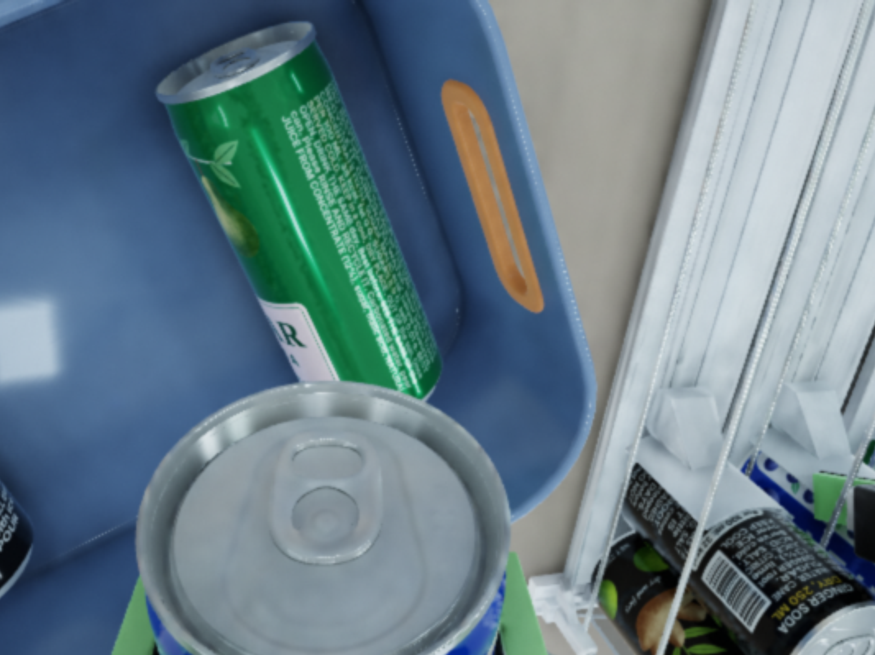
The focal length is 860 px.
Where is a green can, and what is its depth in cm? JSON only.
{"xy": [266, 114], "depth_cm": 24.4}
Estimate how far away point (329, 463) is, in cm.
13.0
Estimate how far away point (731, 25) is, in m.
0.329
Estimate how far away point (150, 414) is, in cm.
32.9
